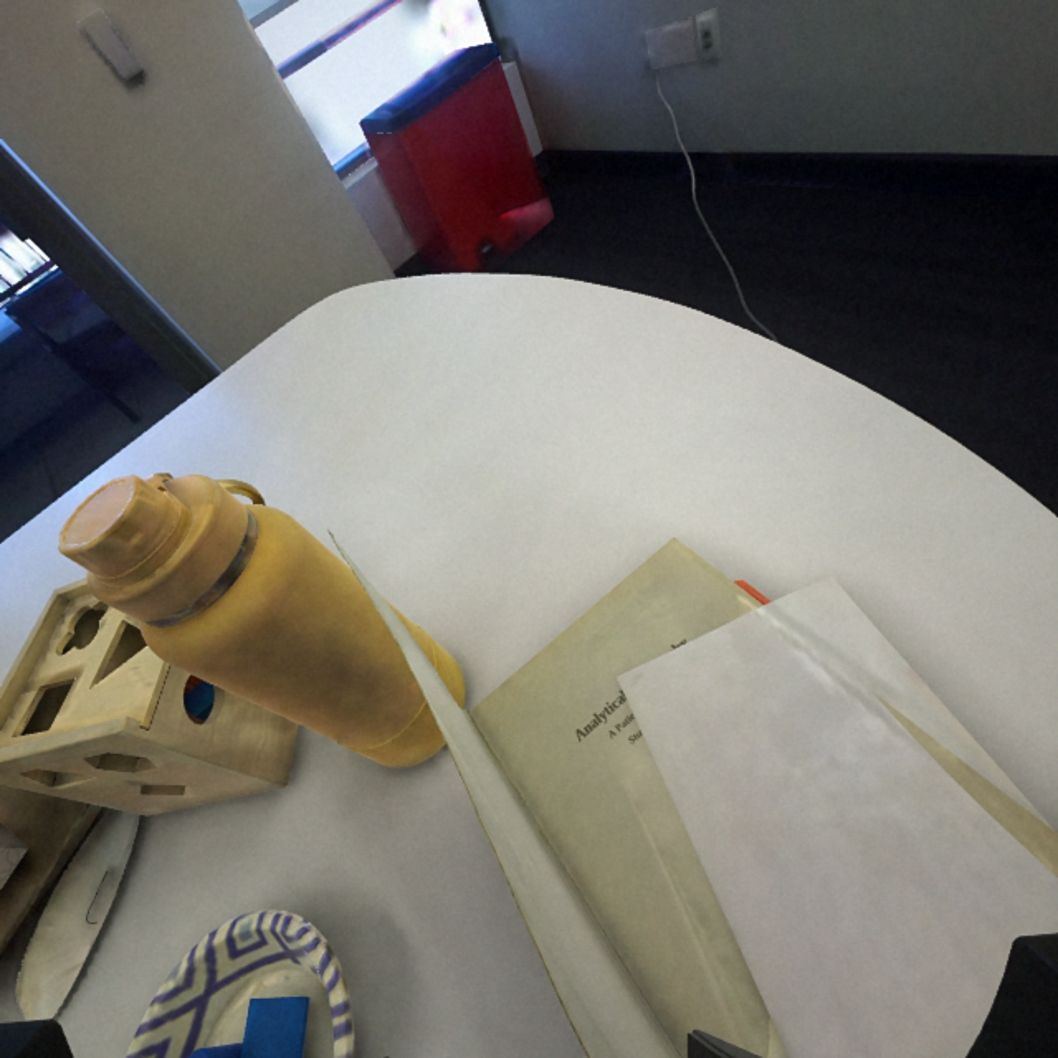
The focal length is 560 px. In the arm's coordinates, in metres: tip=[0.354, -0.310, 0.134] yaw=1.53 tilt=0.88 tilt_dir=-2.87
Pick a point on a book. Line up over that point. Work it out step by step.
Book: pixel (552, 729)
Going straight down, the gripper lands at: (628, 1028)
Error right in the picture ≈ -0.040 m
Error up in the picture ≈ 0.130 m
Picture right, in the arm's axes = (cos(yaw), sin(yaw)) = (cos(1.53), sin(1.53)) = (0.041, 0.999)
Picture up, in the arm's axes = (-sin(yaw), cos(yaw)) = (-0.999, 0.041)
Move = error right × picture right + error up × picture up = -0.040 × (0.041, 0.999) + 0.130 × (-0.999, 0.041) = (-0.132, -0.035) m
Target = tip + move = (0.354, -0.310) + (-0.132, -0.035) = (0.222, -0.345) m
Length of the move = √((-0.132)² + (-0.035)²) = 0.137 m
Lined up to begin with (within 0.02 m)? 0.137 ≥ 0.02, so no
